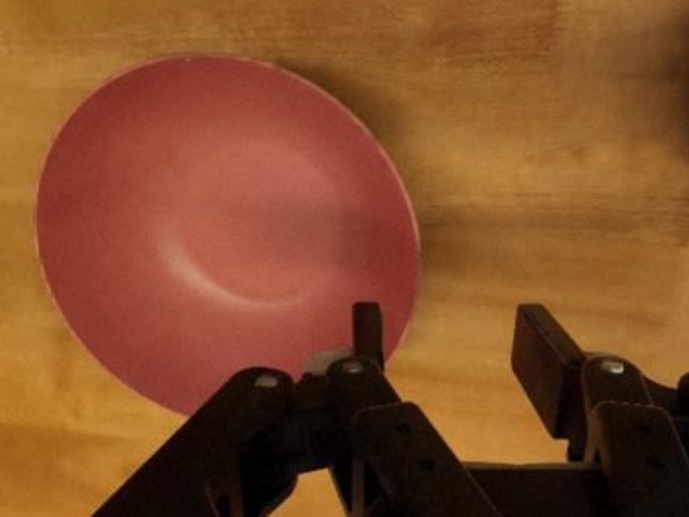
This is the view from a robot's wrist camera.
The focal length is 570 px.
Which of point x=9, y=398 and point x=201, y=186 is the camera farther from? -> point x=9, y=398
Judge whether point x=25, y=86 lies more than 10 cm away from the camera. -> yes
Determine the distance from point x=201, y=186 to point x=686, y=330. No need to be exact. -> 26 cm
